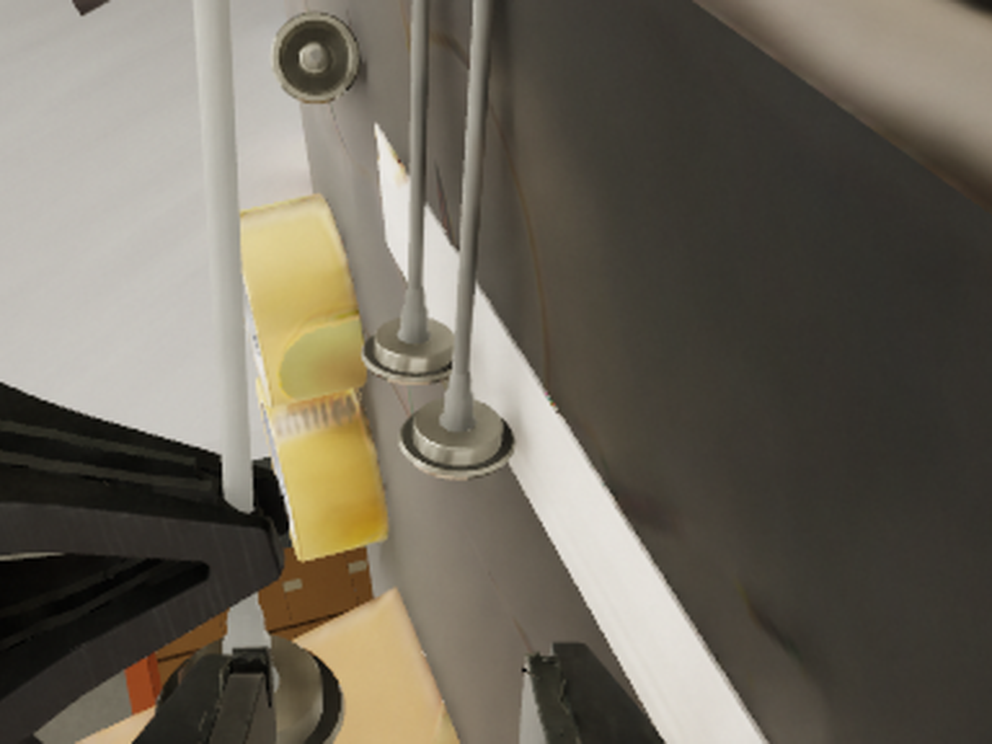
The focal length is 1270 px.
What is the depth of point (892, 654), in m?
0.177
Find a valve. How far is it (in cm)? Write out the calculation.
Pixel: (306, 65)
Endpoints: (271, 58), (361, 58)
Size in pixels = 361 - 271 = 90 px
True size: about 3.2 cm
Depth = focal length * true size / size in pixels = 1270 * 3.2 / 90 = 45.2 cm
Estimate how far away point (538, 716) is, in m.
0.083
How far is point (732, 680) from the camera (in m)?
0.240
